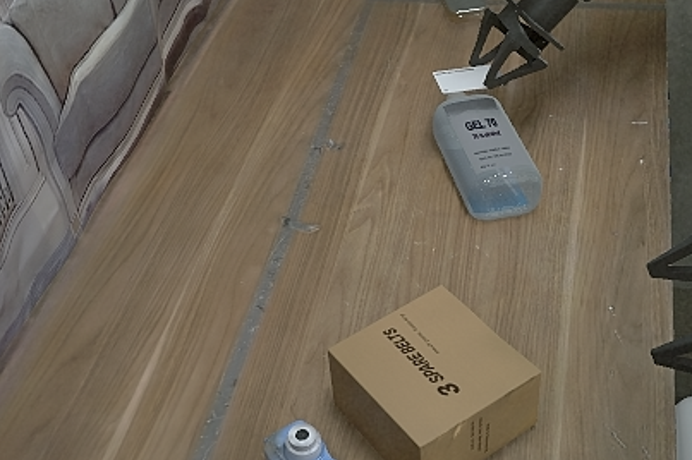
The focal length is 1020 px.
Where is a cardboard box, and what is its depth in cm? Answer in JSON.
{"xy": [442, 388], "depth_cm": 98.2}
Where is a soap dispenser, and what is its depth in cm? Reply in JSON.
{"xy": [490, 186], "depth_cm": 124.5}
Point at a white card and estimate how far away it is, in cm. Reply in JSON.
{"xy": [445, 81], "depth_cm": 133.8}
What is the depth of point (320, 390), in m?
1.108
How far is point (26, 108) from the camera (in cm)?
119.3
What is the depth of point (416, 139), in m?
1.439
